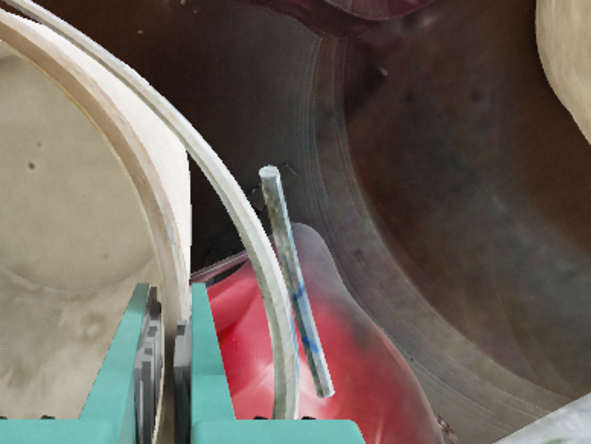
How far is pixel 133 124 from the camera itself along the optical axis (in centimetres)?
14.4

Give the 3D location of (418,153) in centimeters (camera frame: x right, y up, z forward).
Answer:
(10.1, 6.1, 48.0)

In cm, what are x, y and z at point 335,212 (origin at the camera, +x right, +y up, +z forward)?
(3.4, 1.1, 50.9)

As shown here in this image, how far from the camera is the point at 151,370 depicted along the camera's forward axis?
12.1 centimetres

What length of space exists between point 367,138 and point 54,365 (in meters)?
0.316

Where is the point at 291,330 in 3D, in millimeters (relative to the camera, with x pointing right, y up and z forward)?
(-2, -21, 112)

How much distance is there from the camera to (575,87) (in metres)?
0.311

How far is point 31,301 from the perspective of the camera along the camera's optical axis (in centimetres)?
31.0

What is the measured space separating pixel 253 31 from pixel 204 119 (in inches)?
3.65

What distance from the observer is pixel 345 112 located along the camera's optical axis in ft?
1.542

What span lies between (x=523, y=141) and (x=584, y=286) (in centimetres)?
13.9

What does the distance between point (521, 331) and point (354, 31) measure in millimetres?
308

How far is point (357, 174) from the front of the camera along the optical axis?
1.616ft

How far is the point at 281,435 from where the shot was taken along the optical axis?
88 mm

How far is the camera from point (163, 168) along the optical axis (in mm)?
160

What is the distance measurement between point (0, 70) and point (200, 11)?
219 millimetres

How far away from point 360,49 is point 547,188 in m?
0.190

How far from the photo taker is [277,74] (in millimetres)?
461
